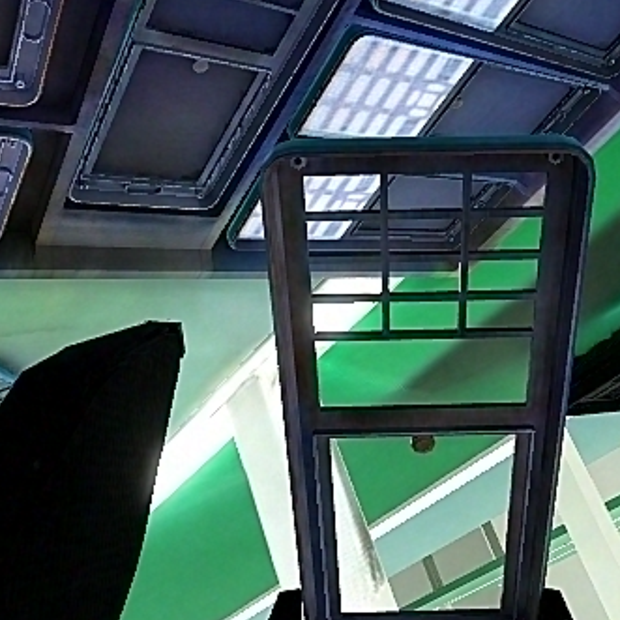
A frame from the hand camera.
* **measured distance pixel column 283, row 15 to pixel column 59, row 596 (mm):** 199
* **estimated depth of pixel column 283, row 15 (mm):** 232
* **pixel column 199, row 210 camera range (mm):** 298
